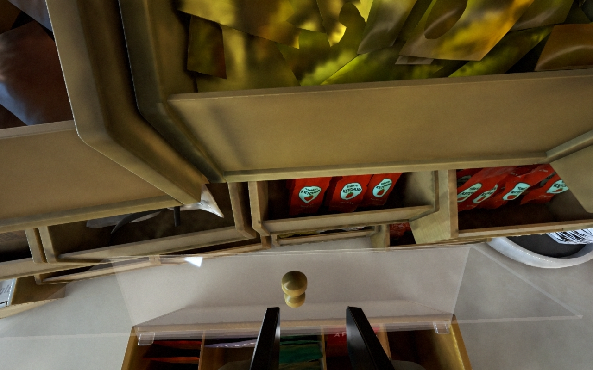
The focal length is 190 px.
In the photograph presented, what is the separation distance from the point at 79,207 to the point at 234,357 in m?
0.298

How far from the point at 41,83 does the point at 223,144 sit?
7.6 centimetres

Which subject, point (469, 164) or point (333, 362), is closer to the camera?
point (469, 164)

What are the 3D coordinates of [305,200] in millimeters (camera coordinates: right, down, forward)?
(9, 16, 189)

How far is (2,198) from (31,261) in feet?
0.514

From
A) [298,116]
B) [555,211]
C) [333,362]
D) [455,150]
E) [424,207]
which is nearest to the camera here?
[298,116]

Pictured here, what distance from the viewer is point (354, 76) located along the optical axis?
6.3 cm

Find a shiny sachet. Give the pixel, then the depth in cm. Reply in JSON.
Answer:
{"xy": [313, 49], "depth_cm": 6.5}

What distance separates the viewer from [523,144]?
82 mm

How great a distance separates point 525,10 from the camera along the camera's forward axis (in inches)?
2.35

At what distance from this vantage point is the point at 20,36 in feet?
0.254

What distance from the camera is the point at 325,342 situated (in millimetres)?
269

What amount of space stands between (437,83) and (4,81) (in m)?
0.154

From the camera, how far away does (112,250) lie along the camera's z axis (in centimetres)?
16.1

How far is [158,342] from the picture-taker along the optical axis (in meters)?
0.219

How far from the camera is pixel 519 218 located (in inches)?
8.13

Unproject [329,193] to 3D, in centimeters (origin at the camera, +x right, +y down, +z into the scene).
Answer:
(3.5, 0.9, 19.9)

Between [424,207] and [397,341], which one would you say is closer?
[424,207]
